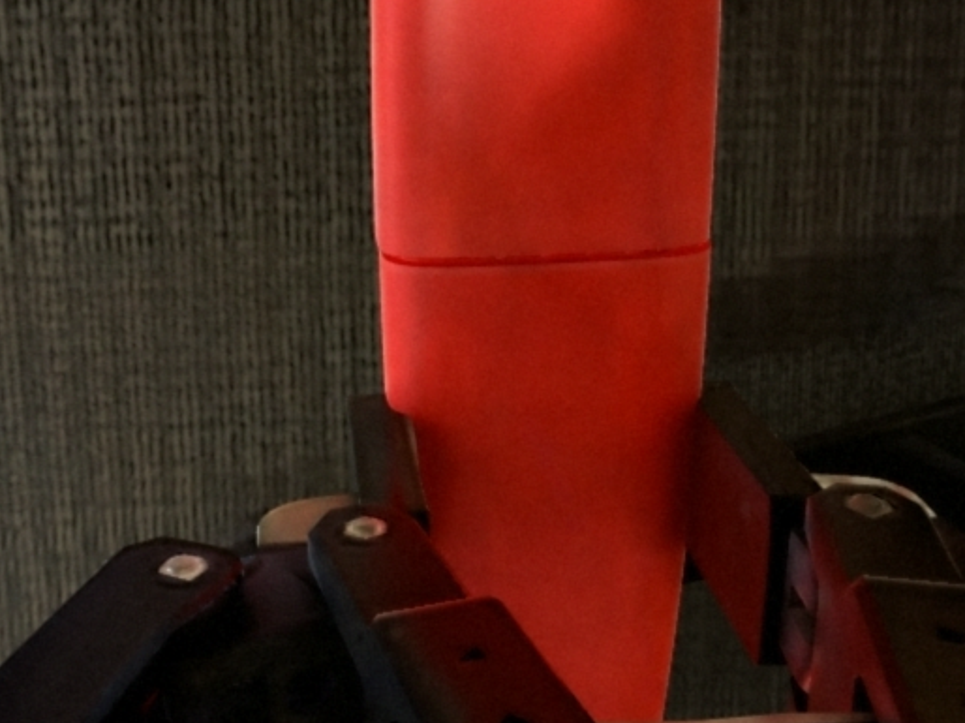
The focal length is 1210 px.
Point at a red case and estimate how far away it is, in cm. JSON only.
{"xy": [487, 70], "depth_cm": 14.1}
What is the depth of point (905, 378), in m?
0.955
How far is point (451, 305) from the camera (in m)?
0.150
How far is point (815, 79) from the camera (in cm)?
91.1
